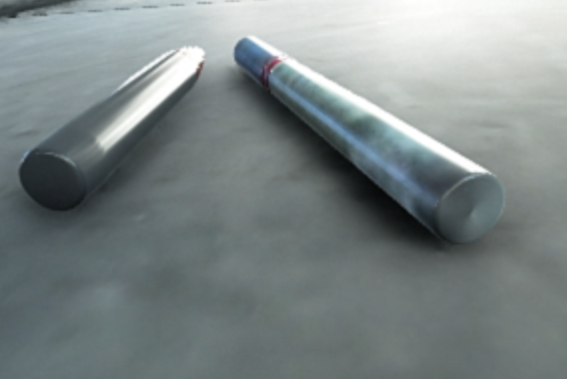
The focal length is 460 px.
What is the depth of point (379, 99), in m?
0.145
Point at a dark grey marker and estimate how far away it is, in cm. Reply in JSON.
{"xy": [83, 161], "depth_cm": 9.4}
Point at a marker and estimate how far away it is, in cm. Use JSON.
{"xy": [417, 161], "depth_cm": 7.8}
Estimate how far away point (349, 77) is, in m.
0.170
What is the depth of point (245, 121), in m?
0.139
